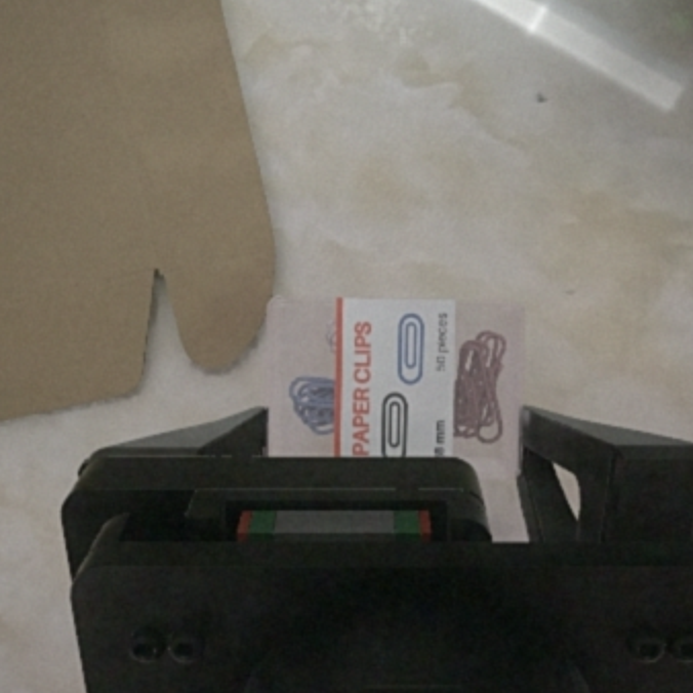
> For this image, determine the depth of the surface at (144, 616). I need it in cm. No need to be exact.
11 cm
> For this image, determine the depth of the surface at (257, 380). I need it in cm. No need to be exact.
31 cm
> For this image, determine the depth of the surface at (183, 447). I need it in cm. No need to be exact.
14 cm
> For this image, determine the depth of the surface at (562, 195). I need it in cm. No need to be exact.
29 cm
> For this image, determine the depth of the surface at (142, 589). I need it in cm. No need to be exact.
11 cm
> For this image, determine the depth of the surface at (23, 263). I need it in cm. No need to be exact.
31 cm
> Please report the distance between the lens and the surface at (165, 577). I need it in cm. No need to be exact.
11 cm
